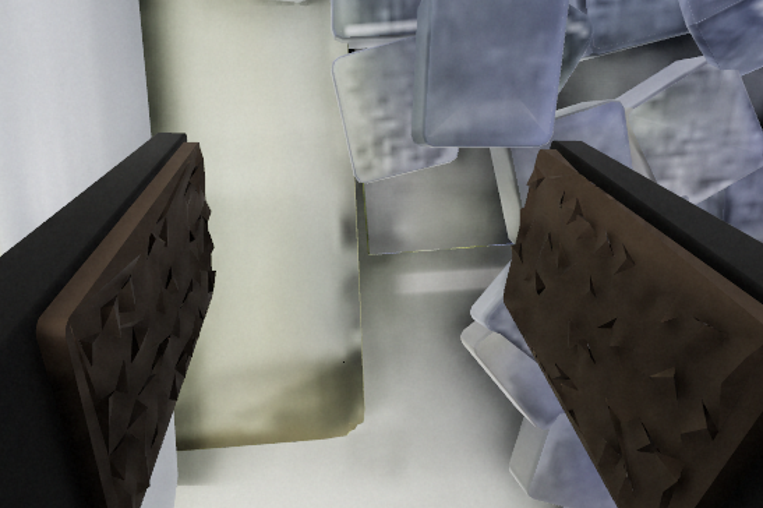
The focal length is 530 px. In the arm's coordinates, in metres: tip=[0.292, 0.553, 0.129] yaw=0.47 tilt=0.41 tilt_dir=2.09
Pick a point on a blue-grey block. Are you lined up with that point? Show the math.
Blue-grey block: at (480, 35)
Going straight down, the gripper lands at: (348, 223)
Offset right in the picture ≈ 0.023 m
Offset up in the picture ≈ 0.037 m
Picture right, in the arm's axes = (cos(yaw), sin(yaw)) = (cos(0.47), sin(0.47)) = (0.892, 0.453)
Picture up, in the arm's axes = (-sin(yaw), cos(yaw)) = (-0.453, 0.892)
Move = offset right × picture right + offset up × picture up = 0.023 × (0.892, 0.453) + 0.037 × (-0.453, 0.892) = (0.004, 0.043) m
Goal = tip + move = (0.292, 0.553) + (0.004, 0.043) = (0.296, 0.596) m
Length of the move = √(0.004² + 0.043²) = 0.043 m
Lined up (within 0.02 m)? 0.043 ≥ 0.02, so no
